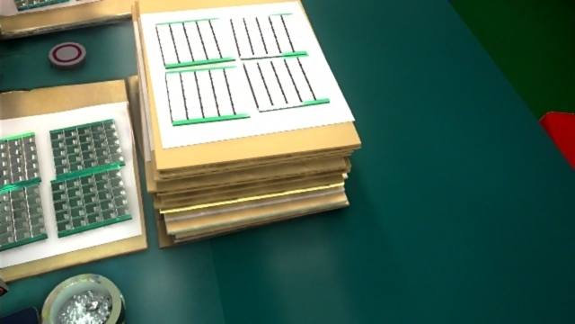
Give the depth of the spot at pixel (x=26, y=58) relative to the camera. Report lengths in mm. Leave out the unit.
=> 951
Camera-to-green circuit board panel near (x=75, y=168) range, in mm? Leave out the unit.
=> 790
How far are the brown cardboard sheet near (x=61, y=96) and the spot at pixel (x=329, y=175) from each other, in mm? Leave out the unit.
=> 505
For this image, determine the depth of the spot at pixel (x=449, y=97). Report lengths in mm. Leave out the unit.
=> 997
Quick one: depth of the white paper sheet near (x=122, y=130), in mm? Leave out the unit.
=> 856
